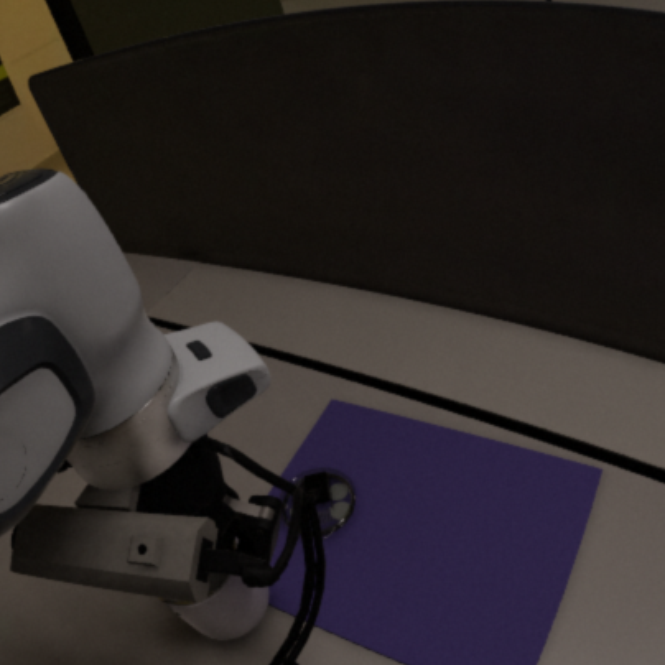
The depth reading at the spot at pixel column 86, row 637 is 53.5 cm.
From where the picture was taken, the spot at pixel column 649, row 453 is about 56.6 cm away.
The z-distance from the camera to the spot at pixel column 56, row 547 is 29.2 cm.
